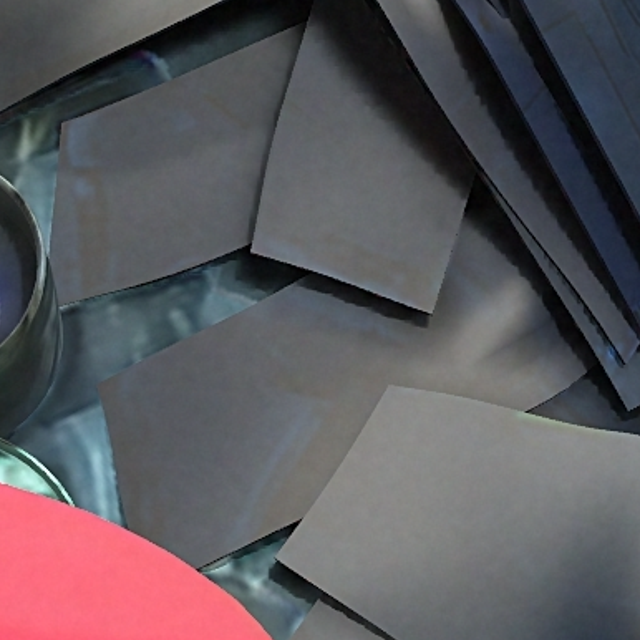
How much distance lies between pixel (441,289) and pixel (554,193), point to point in centimetres? Round it. Write numbers in words. Answer: five centimetres
Tell me how far into the scene pixel (349,19) sits, measured from the camera. (in centimetres) Round it. Write numbers in words. Answer: fifty-six centimetres
what is distance between pixel (196,123) and pixel (305,60)
(in centimetres) Round it. Write numbers in words. Answer: five centimetres
If I'm looking through this camera, how far away is pixel (196,123) in centimetres? Round it. Write numbers in words. Answer: fifty-seven centimetres
